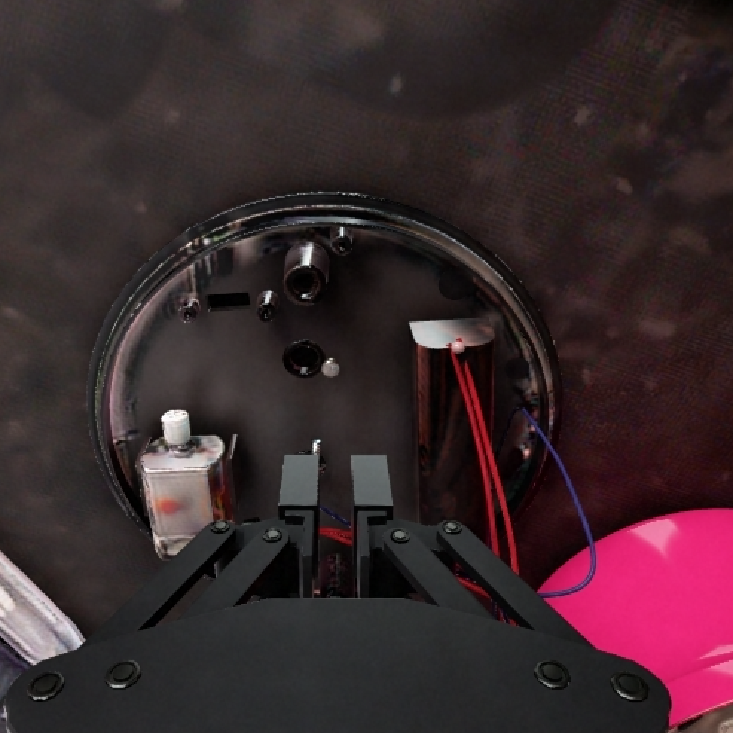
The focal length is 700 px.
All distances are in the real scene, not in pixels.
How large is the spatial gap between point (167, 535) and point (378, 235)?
3.40 inches

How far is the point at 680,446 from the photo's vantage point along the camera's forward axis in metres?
0.188

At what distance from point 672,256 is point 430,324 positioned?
0.190 ft

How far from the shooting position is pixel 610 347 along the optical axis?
174mm

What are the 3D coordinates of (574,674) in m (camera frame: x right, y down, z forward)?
(0.029, 0.043, 0.102)

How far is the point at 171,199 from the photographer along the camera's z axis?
6.00 inches

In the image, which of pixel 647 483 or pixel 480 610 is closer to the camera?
pixel 480 610

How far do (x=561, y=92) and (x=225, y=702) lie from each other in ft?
0.424

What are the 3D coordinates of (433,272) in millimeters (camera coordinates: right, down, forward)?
(15, -22, 160)

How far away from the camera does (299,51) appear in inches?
5.51

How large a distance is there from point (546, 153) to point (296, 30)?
5.9cm

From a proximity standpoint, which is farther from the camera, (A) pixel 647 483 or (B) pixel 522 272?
(A) pixel 647 483

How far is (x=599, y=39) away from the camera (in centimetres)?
14.2

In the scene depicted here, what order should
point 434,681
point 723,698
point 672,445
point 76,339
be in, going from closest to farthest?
point 434,681 < point 723,698 < point 76,339 < point 672,445

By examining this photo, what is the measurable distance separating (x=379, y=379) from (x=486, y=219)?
0.046 m

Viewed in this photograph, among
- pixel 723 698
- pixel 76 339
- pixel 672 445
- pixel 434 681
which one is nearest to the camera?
pixel 434 681

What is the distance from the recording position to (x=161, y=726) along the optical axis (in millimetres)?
92

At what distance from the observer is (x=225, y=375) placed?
169mm

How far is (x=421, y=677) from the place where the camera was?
101mm

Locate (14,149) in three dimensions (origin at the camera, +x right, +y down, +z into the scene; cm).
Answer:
(-7.6, -4.7, 14.6)

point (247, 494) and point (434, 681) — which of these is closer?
point (434, 681)

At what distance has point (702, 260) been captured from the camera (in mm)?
165
